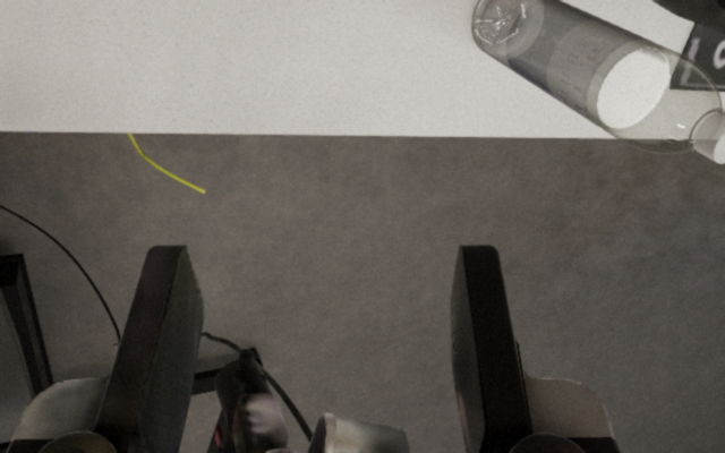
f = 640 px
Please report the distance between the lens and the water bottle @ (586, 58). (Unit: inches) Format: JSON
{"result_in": 19.0}
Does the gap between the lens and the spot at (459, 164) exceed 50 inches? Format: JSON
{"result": true}
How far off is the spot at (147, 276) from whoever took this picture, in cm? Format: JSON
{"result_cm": 11.0}
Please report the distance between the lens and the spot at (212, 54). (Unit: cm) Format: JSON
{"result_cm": 55.7}
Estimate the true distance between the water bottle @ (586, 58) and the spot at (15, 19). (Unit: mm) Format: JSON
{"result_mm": 435}
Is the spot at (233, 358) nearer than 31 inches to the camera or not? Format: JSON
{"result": false}
